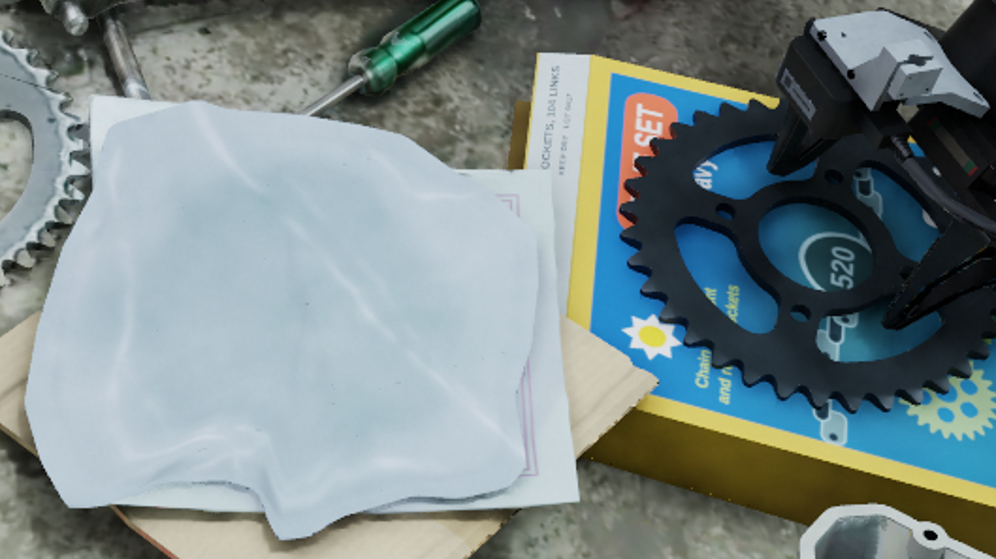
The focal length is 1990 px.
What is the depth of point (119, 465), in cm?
79.1
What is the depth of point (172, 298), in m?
0.848
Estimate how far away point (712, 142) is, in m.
0.976
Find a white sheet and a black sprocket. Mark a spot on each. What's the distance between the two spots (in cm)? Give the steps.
White sheet: pixel (403, 298), depth ≈ 86.0 cm
Black sprocket: pixel (682, 202), depth ≈ 94.5 cm
Difference across the image ≈ 13.0 cm
Depth difference = 94.5 - 86.0 = 8.5 cm
Total distance = √(difference across the image² + depth difference²) = √(13.0² + 8.5²) = 15.5 cm
